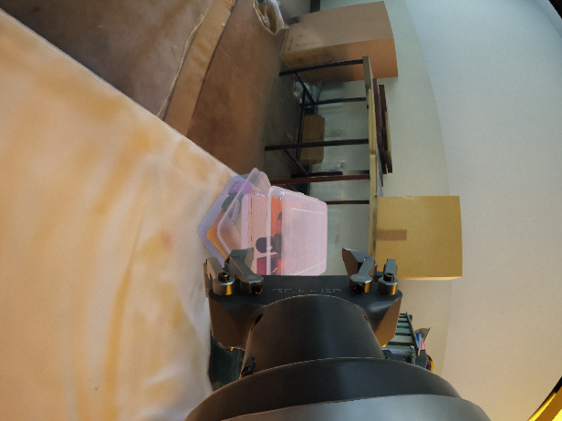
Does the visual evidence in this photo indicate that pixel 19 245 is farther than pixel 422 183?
No

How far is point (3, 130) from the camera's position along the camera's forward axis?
9.9 centimetres

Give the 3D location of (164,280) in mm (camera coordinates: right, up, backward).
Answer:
(-111, -66, -234)

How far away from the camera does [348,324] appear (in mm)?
73

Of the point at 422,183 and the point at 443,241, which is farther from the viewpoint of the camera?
the point at 422,183

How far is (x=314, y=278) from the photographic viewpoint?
139 millimetres

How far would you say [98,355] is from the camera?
0.157m

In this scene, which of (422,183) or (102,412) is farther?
(422,183)

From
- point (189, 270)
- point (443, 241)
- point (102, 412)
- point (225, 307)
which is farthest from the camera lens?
point (443, 241)

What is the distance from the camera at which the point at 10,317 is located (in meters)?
0.099

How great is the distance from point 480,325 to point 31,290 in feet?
6.762

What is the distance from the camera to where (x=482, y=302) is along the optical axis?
4.531ft

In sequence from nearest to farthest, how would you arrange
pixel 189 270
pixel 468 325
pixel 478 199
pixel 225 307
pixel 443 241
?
pixel 225 307, pixel 189 270, pixel 443 241, pixel 468 325, pixel 478 199

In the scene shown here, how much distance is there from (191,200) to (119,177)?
90 mm

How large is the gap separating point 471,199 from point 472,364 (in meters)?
1.169

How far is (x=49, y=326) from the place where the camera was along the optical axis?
126mm

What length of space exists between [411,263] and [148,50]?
150.5 centimetres

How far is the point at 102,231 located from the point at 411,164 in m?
2.046

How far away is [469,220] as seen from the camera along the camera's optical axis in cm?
156.5

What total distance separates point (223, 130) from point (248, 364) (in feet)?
4.692

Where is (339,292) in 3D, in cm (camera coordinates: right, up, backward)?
(2.8, -3.8, -12.1)

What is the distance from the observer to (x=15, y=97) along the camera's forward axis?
0.103m

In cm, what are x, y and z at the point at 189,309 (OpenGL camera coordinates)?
(-9.7, -10.5, -26.1)
